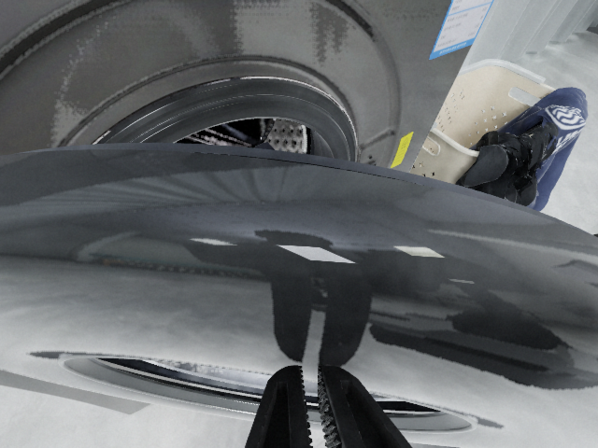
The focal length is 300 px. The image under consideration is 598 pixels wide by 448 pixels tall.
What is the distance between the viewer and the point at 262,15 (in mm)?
192

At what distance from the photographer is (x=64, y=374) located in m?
0.22

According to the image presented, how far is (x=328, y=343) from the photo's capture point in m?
0.06

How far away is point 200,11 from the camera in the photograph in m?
0.17

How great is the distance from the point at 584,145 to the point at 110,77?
1599mm

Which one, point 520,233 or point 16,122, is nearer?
point 520,233

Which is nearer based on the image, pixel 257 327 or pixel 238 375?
pixel 257 327

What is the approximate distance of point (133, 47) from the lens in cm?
16.5

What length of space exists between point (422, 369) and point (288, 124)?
59.5 cm

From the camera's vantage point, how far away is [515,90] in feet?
4.76

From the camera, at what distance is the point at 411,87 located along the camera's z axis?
0.32 m

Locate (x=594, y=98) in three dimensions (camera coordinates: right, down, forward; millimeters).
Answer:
(1301, -557, 1424)

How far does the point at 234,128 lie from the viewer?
23.63 inches

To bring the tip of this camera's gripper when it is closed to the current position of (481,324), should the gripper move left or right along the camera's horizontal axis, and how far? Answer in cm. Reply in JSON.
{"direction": "right", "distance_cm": 3.1}

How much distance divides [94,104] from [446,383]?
0.22 meters

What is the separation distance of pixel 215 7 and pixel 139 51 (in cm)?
5.1

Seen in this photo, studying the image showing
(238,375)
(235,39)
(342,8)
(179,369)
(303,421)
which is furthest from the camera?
(238,375)

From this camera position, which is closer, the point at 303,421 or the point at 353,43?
the point at 303,421

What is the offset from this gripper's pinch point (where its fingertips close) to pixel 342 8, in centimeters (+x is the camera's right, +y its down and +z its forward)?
(2.7, -19.5, 14.0)

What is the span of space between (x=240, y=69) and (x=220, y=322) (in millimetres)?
207

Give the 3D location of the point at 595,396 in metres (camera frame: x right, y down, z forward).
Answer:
(0.070, 0.041, 0.076)

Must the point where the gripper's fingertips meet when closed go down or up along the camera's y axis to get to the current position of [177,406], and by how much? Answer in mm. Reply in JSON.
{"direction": "down", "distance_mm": 169}

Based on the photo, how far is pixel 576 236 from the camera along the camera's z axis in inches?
2.59

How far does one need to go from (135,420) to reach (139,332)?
2.381 ft

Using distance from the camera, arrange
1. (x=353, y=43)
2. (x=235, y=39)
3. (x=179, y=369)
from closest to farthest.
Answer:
(x=235, y=39), (x=353, y=43), (x=179, y=369)

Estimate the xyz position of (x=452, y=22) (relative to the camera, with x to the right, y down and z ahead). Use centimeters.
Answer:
(13.9, -18.4, 28.4)

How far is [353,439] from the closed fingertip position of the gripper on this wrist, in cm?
2.9
